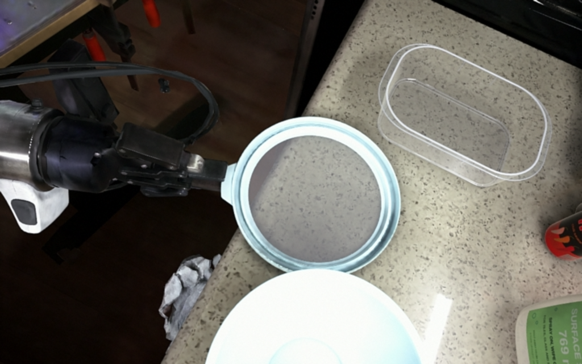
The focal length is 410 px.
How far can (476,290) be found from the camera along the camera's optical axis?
0.455m

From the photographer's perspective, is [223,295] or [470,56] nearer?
[223,295]

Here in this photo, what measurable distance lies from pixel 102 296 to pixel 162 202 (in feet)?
1.068

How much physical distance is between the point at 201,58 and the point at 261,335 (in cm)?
134.6

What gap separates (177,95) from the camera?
1.482m

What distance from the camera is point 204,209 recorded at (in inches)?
52.69

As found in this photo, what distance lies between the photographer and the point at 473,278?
0.460 m

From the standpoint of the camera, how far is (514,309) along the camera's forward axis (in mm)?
453

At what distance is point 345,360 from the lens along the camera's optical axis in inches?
15.98

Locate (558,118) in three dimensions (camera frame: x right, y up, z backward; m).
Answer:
(0.362, 0.086, -0.560)

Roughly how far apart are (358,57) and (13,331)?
1185 millimetres

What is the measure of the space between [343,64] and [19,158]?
385mm

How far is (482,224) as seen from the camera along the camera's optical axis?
48.6cm

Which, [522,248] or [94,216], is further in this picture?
[94,216]

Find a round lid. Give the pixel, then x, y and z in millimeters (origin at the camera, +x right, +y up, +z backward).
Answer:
[336,201], at (52, -22, -469)

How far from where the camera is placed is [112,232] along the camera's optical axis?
4.180 ft

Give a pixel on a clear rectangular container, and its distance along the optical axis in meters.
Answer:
(462, 152), 0.516 meters

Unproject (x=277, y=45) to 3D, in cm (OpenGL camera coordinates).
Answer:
(-5.2, 53.2, -162.0)
